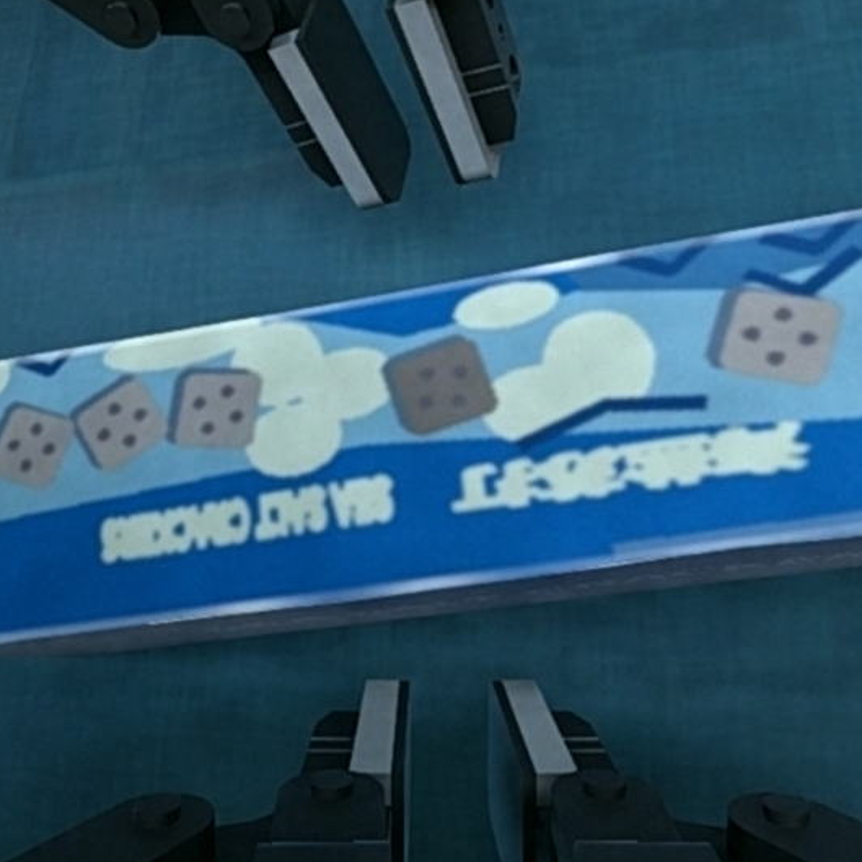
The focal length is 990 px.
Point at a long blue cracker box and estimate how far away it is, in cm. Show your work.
Location: (207, 522)
Edges: (446, 283), (484, 609)
Apparent span = √((484 − 446)² + (609 − 283)²) = 328 px
Physical span ≈ 5.5 cm
Distance = focal length × physical span ÷ apparent span = 990 × 5.5 ÷ 328 = 16.6 cm
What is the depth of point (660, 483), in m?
0.141
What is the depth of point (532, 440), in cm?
14.7
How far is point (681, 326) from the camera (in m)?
0.147
